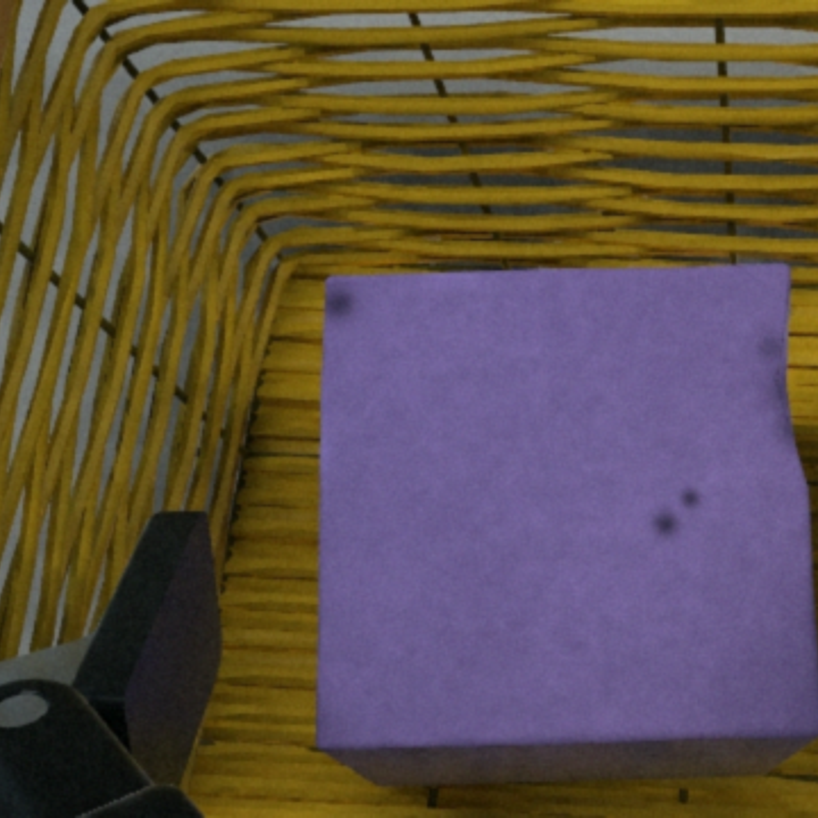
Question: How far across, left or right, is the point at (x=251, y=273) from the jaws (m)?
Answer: Best guess: 0.049 m left.

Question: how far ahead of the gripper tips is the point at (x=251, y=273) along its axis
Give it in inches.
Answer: Around 2.5 in forward.

